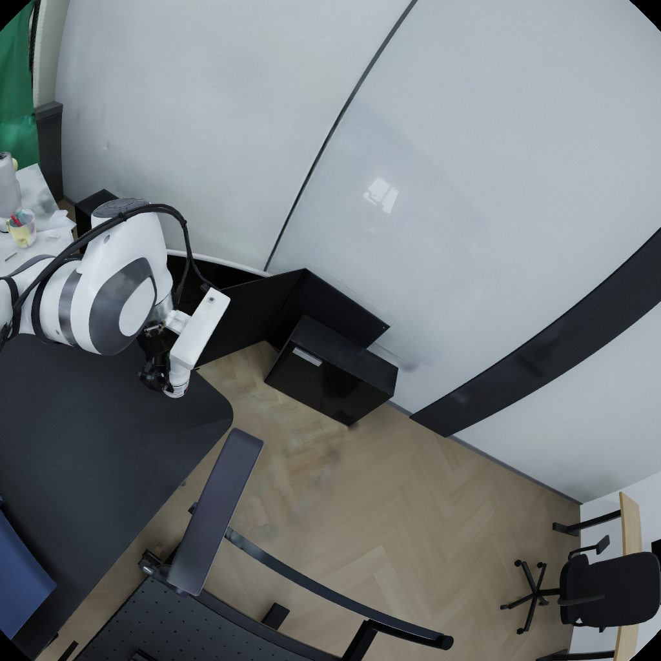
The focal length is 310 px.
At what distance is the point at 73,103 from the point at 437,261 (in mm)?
2205

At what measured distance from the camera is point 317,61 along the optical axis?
2.468 feet

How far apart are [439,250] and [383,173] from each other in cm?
36.1

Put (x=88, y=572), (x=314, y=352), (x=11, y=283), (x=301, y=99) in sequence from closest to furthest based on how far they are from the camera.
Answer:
1. (x=11, y=283)
2. (x=88, y=572)
3. (x=301, y=99)
4. (x=314, y=352)

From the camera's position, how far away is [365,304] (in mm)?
1396

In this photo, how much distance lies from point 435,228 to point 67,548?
4.586 ft

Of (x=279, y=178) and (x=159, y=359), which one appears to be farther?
(x=279, y=178)

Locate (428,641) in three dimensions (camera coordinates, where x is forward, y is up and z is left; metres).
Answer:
(0.299, -0.511, -0.162)

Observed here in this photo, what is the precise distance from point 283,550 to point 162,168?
1.864 m

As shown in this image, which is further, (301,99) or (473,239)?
(473,239)

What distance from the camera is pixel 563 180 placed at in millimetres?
749

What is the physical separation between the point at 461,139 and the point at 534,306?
2.443 ft

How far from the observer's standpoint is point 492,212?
93.3 cm

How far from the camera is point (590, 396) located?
129.6cm

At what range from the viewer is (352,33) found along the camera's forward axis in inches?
25.90

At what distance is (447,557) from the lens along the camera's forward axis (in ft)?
4.513

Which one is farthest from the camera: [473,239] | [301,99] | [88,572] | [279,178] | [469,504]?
[469,504]

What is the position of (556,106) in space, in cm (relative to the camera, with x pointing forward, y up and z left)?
(59.8, 71.0, -71.8)

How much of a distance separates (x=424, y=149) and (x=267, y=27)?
72.6cm

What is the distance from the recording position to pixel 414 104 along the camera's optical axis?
30.54 inches

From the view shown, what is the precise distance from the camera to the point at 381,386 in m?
1.330

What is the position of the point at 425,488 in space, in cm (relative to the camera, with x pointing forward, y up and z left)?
(161.0, -94.3, -56.9)
